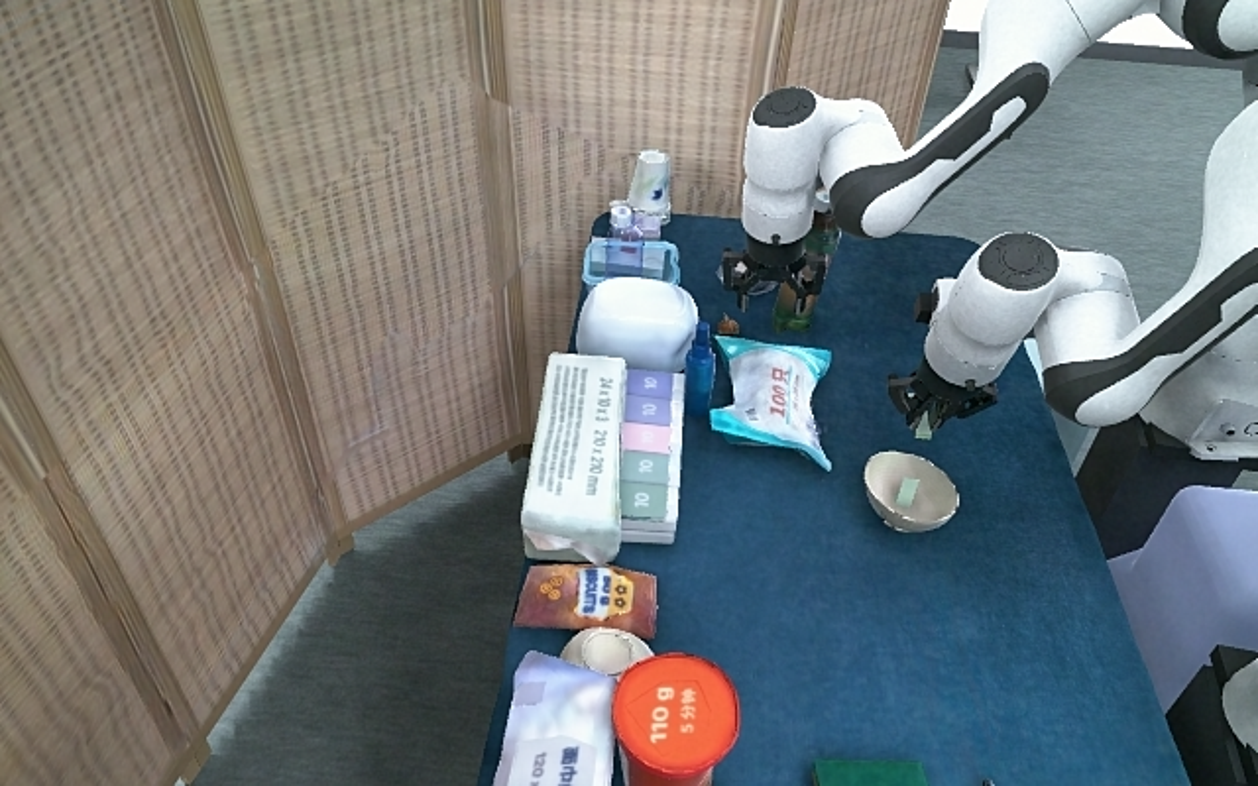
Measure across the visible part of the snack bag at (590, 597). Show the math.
Physical size ≈ 15.3 cm
Edge pixels: (521, 591), (656, 604)
Apparent size = √((656 − 521)² + (604 − 591)²) = 136 px
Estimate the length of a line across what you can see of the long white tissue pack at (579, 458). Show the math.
Physical size ≈ 10.7 cm
Edge pixels: (531, 457), (618, 459)
Apparent size = √((618 − 531)² + (459 − 457)²) = 87 px
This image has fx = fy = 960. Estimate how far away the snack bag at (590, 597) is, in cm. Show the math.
Depth = focal length × physical size / apparent size = 960 × 15.3 / 136 = 108.0 cm
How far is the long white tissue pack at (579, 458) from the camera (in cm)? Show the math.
Depth = focal length × physical size / apparent size = 960 × 10.7 / 87 = 118.1 cm
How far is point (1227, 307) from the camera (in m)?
0.82
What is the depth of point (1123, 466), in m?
1.40
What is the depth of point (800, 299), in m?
1.31
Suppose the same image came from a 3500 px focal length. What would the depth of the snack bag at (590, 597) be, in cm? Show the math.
Depth = focal length × physical size / apparent size = 3500 × 15.3 / 136 = 393.8 cm
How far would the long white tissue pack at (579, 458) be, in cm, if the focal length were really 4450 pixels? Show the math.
Depth = focal length × physical size / apparent size = 4450 × 10.7 / 87 = 547.3 cm
